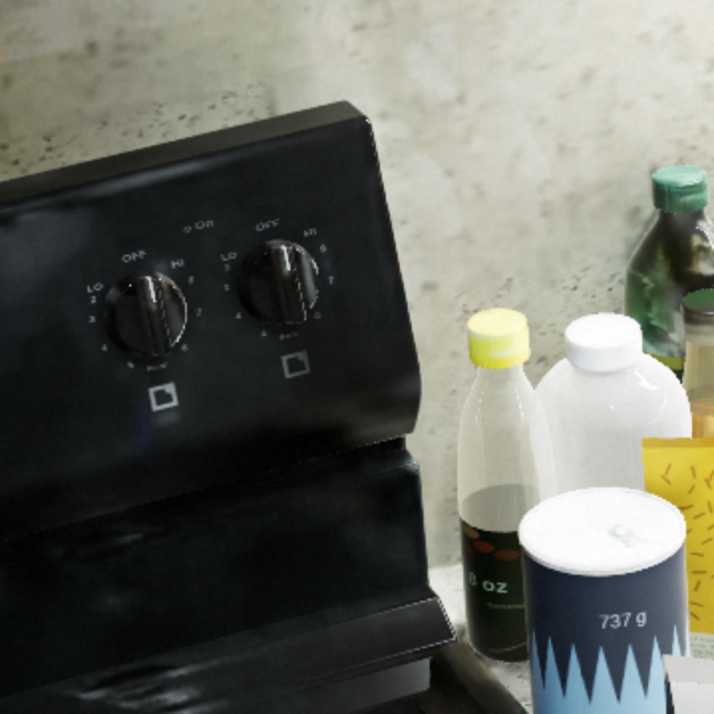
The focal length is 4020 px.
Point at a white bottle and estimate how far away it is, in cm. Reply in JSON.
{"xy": [567, 450], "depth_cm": 212.5}
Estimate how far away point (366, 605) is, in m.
2.179
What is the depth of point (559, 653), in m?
2.082
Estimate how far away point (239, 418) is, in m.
2.102
